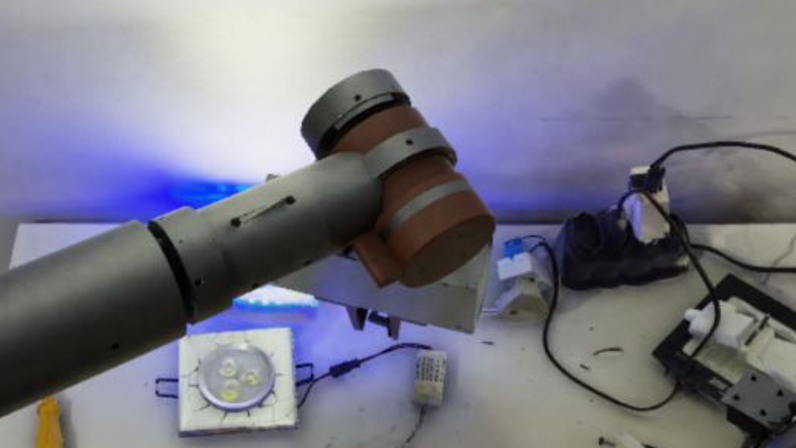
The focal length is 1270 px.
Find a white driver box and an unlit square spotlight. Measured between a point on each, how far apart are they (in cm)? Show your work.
White driver box: pixel (430, 394), depth ≈ 90.2 cm
Unlit square spotlight: pixel (213, 371), depth ≈ 91.6 cm
Offset in the image plane ≈ 15.6 cm
Depth offset = 91.6 - 90.2 = 1.4 cm
Straight-line distance = √(offset in the image plane² + depth offset²) = √(15.6² + 1.4²) = 15.7 cm
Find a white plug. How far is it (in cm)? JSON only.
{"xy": [761, 342], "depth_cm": 88.6}
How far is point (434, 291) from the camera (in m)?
0.772
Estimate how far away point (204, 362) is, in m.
0.918
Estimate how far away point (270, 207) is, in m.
0.582
